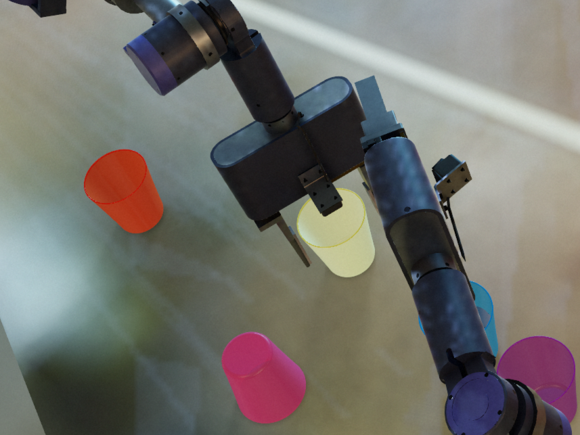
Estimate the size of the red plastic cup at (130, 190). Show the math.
Real size ≈ 10.3 cm
Opposite edges: (96, 160), (160, 217)
Size in the image = √((160 − 96)² + (217 − 160)²) = 86 px
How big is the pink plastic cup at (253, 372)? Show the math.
Real size ≈ 10.5 cm
Opposite edges: (226, 345), (292, 411)
Size in the image = √((292 − 226)² + (411 − 345)²) = 93 px
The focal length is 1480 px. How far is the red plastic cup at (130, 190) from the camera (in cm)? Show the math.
Depth = focal length × real size ÷ size in the image = 1480 × 10.3 ÷ 86 = 177.3 cm
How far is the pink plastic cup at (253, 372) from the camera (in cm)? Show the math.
Depth = focal length × real size ÷ size in the image = 1480 × 10.5 ÷ 93 = 167.1 cm
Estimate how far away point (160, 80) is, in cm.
137.4
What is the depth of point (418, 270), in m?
1.218
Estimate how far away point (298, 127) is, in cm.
148.9
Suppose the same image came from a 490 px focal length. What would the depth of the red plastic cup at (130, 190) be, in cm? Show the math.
Depth = focal length × real size ÷ size in the image = 490 × 10.3 ÷ 86 = 58.7 cm
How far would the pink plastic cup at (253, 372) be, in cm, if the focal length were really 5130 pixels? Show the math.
Depth = focal length × real size ÷ size in the image = 5130 × 10.5 ÷ 93 = 579.2 cm
